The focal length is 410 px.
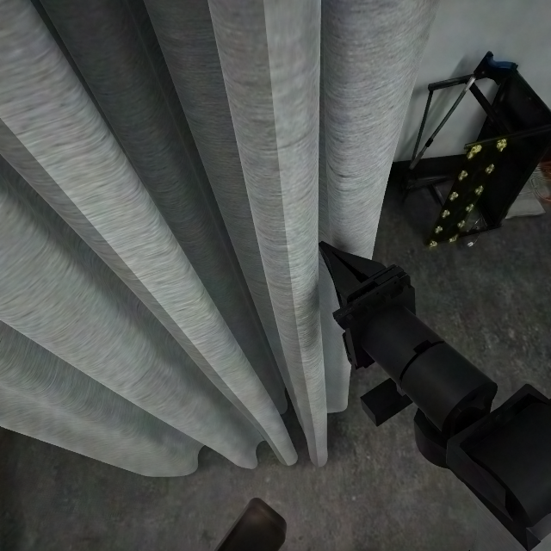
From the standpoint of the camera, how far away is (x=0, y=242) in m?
0.335

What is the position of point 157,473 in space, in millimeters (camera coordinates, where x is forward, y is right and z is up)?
(1403, -403, -678)

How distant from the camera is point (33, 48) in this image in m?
0.223

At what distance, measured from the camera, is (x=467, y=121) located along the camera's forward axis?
1.826 m

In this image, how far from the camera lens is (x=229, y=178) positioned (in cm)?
43.3

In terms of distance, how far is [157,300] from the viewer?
44.8 centimetres

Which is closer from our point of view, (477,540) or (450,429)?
(450,429)

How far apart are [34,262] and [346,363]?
26.50 inches

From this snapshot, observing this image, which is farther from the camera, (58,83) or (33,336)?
(33,336)

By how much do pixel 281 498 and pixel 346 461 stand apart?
0.887 feet

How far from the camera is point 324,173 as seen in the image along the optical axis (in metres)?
0.454

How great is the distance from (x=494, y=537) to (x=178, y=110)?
0.533 meters

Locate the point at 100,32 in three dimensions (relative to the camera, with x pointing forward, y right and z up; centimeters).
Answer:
(30.7, -13.1, 18.3)

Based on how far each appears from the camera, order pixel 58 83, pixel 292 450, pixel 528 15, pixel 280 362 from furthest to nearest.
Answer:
pixel 528 15 → pixel 292 450 → pixel 280 362 → pixel 58 83

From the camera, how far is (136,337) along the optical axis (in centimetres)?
55.0

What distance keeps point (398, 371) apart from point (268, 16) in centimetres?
27.9

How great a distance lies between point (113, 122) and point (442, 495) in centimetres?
158.8

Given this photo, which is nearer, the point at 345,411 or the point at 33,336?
the point at 33,336

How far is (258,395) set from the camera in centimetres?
81.7

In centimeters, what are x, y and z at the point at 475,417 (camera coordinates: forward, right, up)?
(31.3, 15.3, -10.9)

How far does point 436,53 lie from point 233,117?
1623 mm

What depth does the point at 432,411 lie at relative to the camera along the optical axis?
0.318 metres

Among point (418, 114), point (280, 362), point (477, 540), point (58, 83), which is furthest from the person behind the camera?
point (418, 114)
